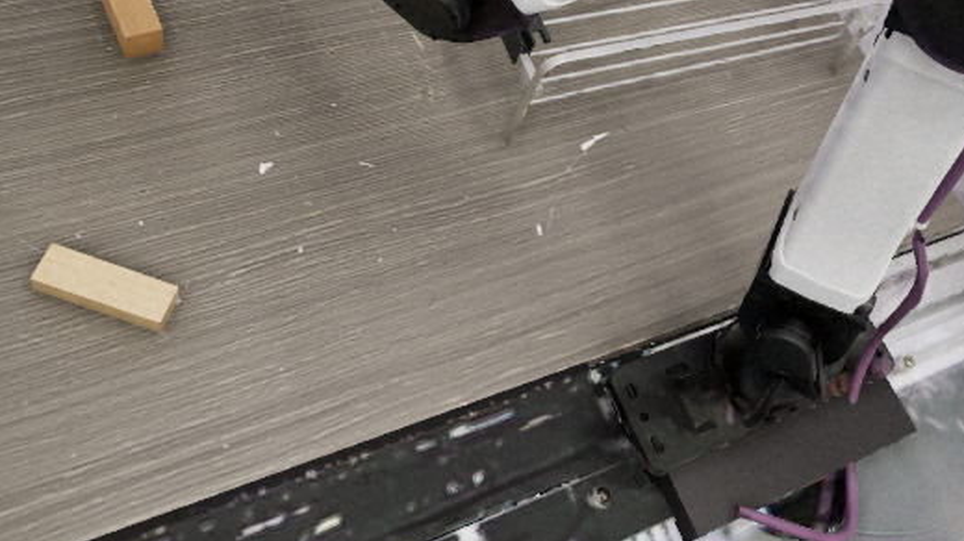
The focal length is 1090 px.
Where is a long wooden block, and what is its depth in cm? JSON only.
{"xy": [67, 275], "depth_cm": 61.5}
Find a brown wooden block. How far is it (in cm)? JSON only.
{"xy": [132, 10], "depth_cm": 70.8}
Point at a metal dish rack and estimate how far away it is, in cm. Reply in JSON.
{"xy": [531, 78], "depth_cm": 72.1}
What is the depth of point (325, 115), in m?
0.74
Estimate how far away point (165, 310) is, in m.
0.62
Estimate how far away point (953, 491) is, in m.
0.73
